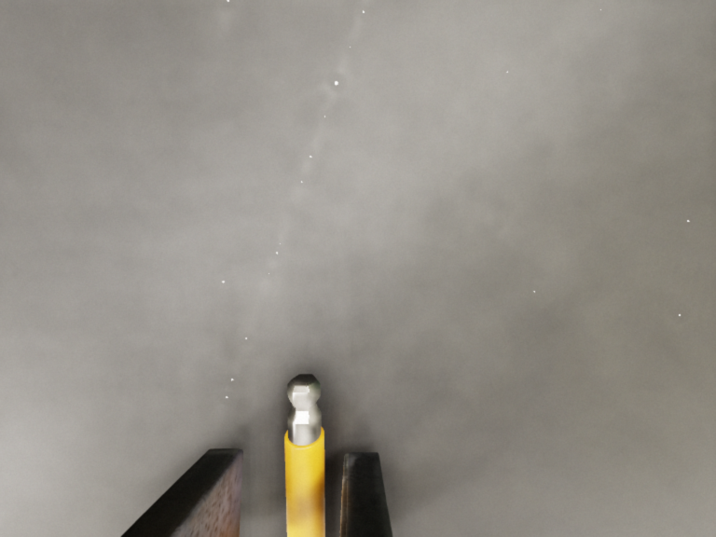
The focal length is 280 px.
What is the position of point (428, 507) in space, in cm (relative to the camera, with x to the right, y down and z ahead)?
(1.5, 5.2, 6.1)

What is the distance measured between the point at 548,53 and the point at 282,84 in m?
0.047

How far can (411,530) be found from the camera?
0.062 metres

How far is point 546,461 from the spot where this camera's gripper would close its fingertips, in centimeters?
5.3

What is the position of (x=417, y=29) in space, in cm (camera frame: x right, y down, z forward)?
(1.0, -4.1, 4.8)

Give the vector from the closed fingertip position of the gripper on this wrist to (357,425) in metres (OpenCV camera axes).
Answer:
(0.013, -0.014, 0.002)

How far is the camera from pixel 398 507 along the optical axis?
0.199 ft

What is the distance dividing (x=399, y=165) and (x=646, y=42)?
0.152 feet

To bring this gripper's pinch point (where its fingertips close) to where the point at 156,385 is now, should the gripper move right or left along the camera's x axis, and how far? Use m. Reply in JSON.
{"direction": "left", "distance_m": 0.029}

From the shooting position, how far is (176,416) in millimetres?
59

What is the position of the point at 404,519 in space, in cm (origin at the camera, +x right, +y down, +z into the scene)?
(1.0, 5.5, 6.1)

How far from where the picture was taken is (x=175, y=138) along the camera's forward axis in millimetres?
51

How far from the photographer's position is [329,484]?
60mm

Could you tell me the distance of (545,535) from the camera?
0.201 ft

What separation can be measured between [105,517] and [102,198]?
7.1 cm

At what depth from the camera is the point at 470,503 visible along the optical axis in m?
0.060

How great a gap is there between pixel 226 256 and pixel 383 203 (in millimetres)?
32

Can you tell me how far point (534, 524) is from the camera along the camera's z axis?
6.1 cm

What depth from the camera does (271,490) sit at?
0.061 m

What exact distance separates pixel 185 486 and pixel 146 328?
0.030 m

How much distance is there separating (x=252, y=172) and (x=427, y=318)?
0.043 meters
